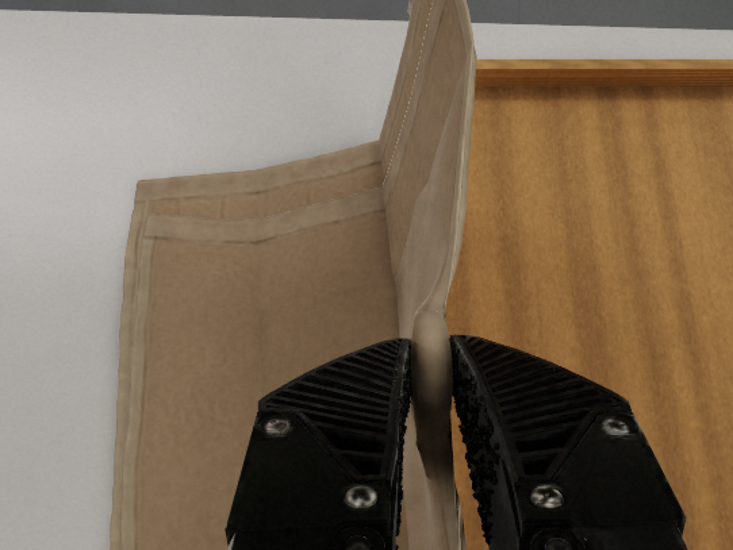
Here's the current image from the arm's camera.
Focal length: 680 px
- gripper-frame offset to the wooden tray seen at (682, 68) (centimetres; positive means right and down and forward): 17.6, -3.9, 31.8
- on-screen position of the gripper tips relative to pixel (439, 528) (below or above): above
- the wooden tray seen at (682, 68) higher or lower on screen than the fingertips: higher
